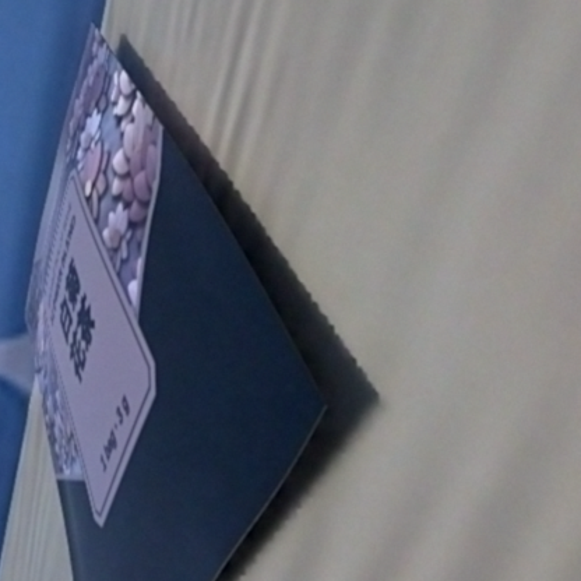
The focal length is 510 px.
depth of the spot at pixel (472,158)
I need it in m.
0.033m

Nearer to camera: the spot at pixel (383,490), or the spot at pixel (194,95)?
the spot at pixel (383,490)

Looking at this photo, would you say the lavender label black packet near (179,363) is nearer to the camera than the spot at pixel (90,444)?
yep

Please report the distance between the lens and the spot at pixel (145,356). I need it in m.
0.061m

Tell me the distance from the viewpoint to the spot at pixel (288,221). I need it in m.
0.048m

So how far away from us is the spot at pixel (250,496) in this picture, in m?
0.043m

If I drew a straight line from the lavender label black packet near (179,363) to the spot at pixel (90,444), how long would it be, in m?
0.036m

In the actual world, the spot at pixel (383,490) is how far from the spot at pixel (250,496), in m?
0.011m

